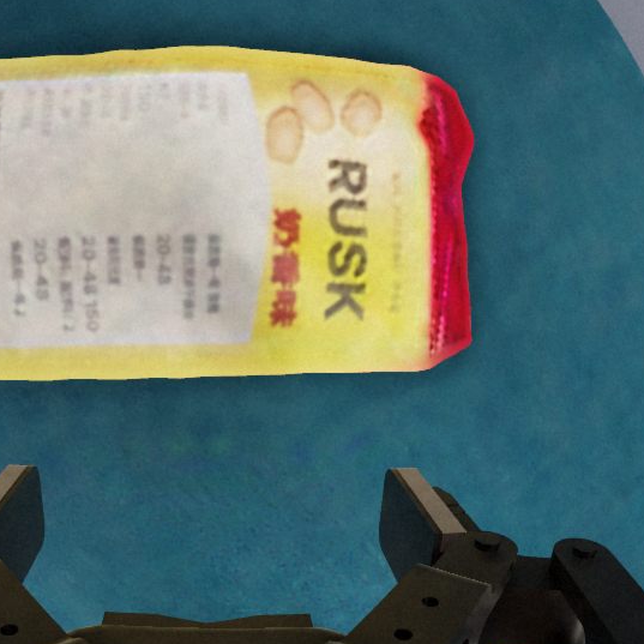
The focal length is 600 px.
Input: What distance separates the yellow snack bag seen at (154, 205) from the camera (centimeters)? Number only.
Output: 15.7
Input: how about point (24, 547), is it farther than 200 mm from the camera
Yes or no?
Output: No.
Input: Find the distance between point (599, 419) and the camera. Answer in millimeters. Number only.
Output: 245
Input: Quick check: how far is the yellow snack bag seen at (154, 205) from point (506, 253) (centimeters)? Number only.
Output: 13.5
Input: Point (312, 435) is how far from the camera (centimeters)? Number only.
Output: 22.4
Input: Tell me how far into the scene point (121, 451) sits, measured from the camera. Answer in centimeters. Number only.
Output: 21.3
